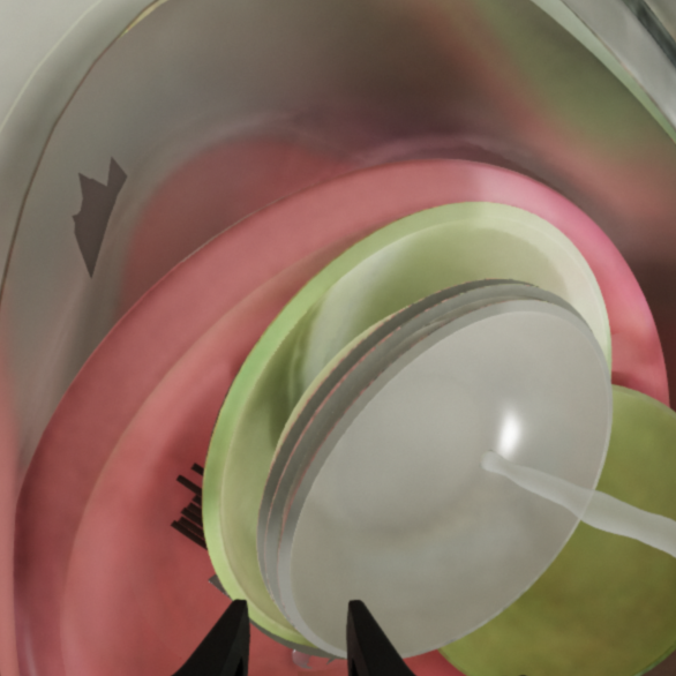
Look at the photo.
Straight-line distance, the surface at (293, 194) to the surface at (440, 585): 186 millimeters.
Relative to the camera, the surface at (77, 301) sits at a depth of 142 millimeters.
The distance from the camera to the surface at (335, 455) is 176 millimeters.
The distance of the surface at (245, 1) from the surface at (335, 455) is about 155 millimeters.
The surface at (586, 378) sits 174 millimeters from the camera.
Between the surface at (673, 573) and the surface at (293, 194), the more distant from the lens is the surface at (673, 573).
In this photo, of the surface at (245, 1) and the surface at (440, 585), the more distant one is the surface at (440, 585).
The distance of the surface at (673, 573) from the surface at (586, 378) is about 178 millimeters.
